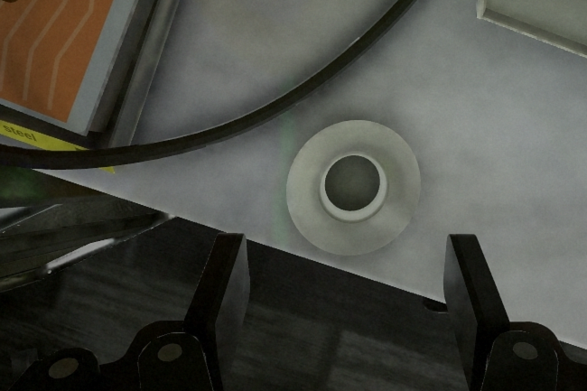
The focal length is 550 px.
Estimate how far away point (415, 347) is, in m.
1.234
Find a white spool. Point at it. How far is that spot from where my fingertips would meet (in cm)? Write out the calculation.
Where the fingertips would meet: pixel (347, 246), depth ≈ 15.9 cm
White spool: pixel (358, 235), depth ≈ 17.6 cm
Forward = object depth − fingertip depth = 17.6 − 15.9 = 1.7 cm
Right of the fingertips ≈ 0.4 cm
Down from the fingertips ≈ 0.0 cm
Distance = √(forward² + right² + down²) = √(1.7² + 0.4² + 0.0²) = 1.7 cm
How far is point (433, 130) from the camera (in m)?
0.213
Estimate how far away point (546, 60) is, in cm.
21.5
